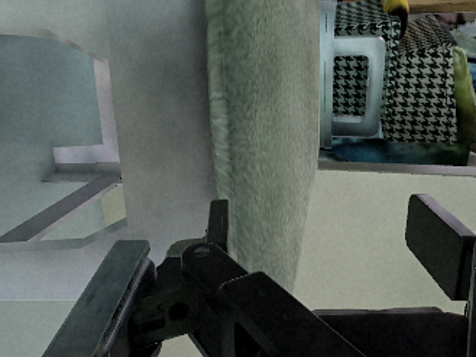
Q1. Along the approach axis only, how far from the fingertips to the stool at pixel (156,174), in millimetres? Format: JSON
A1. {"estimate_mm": 123}

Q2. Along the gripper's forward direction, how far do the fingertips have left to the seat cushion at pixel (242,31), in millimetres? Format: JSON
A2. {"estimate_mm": 69}

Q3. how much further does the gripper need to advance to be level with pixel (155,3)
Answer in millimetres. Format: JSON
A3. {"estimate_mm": 122}

